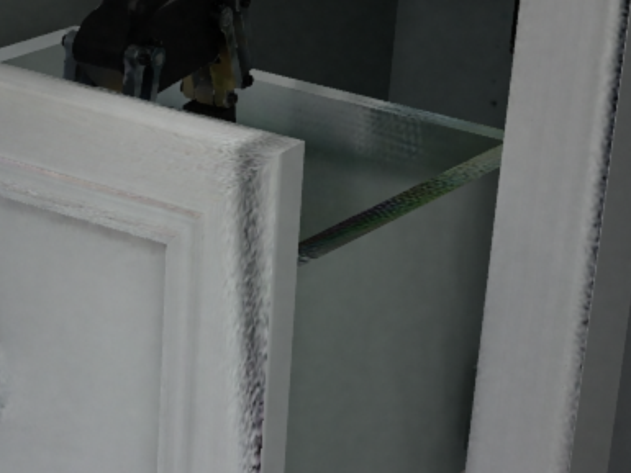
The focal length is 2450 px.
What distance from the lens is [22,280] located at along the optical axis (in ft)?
3.274

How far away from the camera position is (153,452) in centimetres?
98.8

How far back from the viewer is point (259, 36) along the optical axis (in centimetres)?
147.6

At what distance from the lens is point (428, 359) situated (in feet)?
3.581

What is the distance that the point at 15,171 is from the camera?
0.974 meters

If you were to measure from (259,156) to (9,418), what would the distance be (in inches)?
7.52

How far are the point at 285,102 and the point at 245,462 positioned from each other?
0.959ft

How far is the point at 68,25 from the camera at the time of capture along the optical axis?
1.298 metres

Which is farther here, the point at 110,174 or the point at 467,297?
the point at 467,297

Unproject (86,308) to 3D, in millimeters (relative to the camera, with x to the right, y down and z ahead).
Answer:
(-92, 29, 984)

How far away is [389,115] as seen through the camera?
1.174 m

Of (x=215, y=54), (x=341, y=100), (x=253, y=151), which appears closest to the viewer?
(x=253, y=151)

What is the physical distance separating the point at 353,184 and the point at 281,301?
0.883ft

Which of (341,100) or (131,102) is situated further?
(341,100)

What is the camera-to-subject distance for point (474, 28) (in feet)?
5.241

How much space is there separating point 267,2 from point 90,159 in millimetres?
539

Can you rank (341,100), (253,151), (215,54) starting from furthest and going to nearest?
(341,100)
(215,54)
(253,151)

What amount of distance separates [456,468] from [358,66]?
49.9 cm

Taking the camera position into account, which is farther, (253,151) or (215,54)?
(215,54)

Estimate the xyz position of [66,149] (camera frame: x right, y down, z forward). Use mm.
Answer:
(-97, -34, 955)

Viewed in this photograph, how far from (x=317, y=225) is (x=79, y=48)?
0.763 feet

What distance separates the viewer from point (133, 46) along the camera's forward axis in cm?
100.8

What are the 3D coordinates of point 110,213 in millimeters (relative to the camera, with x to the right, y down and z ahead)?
(-80, -9, 955)
